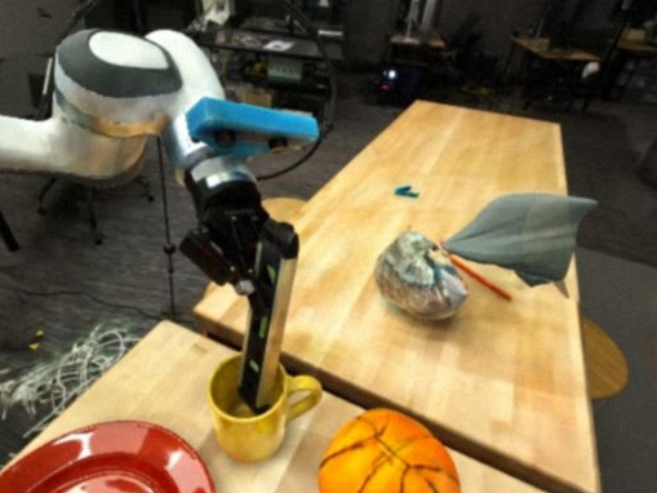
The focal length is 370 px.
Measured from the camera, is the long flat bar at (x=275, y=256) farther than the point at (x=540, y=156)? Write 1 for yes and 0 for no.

0

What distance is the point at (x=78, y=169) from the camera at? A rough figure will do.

41 cm

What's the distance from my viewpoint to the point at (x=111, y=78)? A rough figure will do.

33 cm

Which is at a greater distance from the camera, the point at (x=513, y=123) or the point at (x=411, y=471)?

the point at (x=513, y=123)

